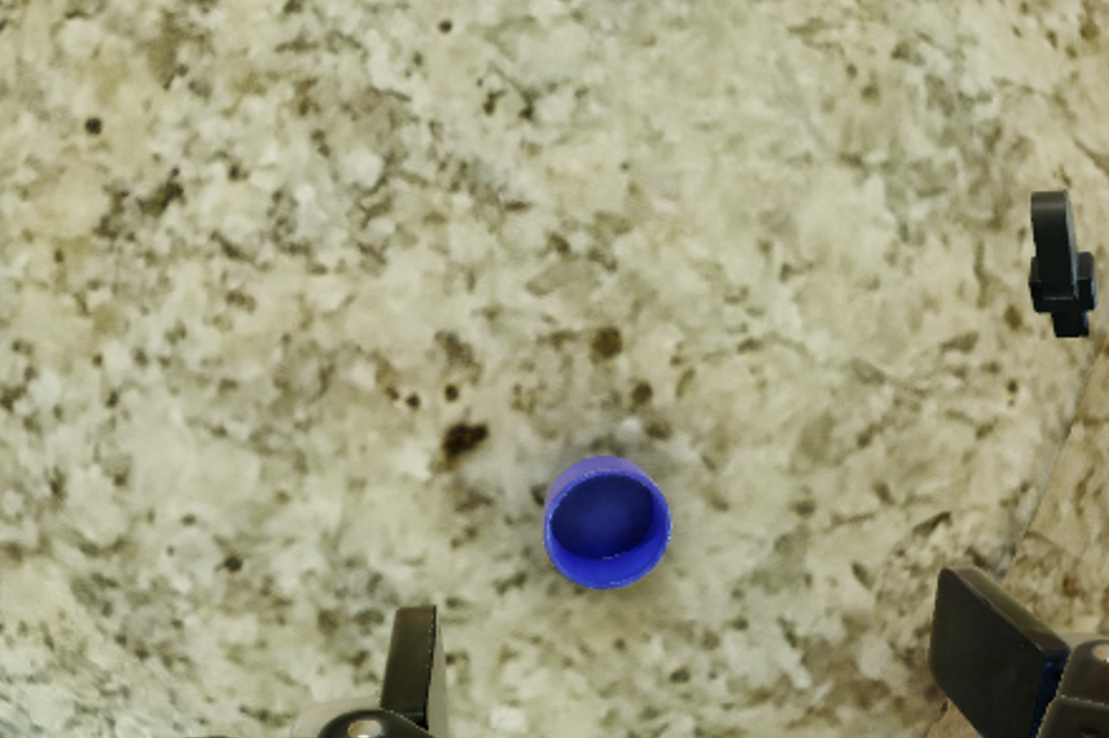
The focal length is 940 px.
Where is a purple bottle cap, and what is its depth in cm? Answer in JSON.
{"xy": [598, 550], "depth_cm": 23.2}
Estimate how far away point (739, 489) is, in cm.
23.2
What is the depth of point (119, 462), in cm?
22.3
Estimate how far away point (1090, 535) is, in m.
0.211
